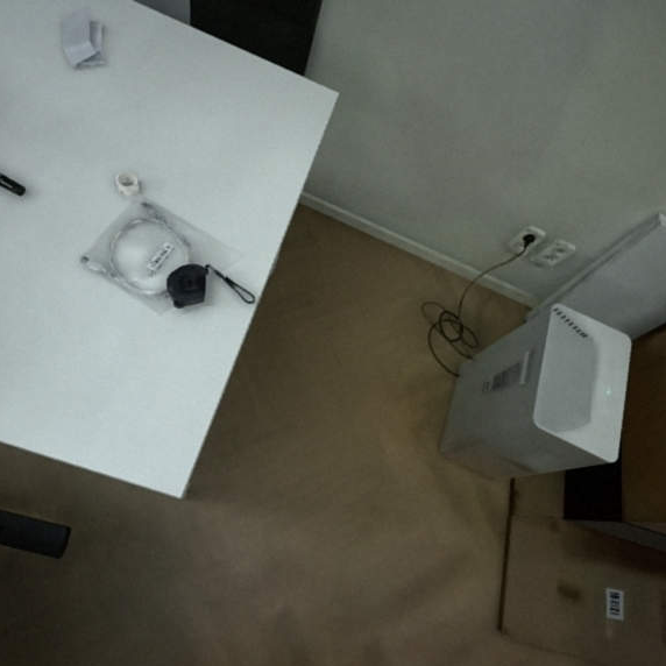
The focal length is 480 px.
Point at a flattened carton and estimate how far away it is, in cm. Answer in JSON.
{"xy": [575, 588], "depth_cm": 146.2}
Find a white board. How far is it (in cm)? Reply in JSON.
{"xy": [544, 304], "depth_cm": 169.3}
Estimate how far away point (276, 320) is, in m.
1.546
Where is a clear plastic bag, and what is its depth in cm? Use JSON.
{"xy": [130, 238], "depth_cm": 72.2}
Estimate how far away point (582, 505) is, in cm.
147.1
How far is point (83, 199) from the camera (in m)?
0.740
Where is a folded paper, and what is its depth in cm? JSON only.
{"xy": [77, 47], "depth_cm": 81.6}
